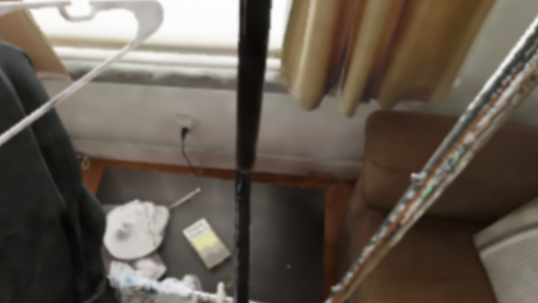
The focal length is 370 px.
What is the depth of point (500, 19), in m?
1.198
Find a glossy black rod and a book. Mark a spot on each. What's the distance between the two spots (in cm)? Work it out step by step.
Glossy black rod: pixel (252, 0), depth ≈ 7.2 cm
Book: pixel (203, 246), depth ≈ 132.9 cm
Offset across the image ≈ 28.4 cm
Depth offset = 132.9 - 7.2 = 125.7 cm
Straight-line distance = √(offset across the image² + depth offset²) = √(28.4² + 125.7²) = 128.9 cm
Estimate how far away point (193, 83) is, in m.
1.529
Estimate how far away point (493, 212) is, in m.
1.329
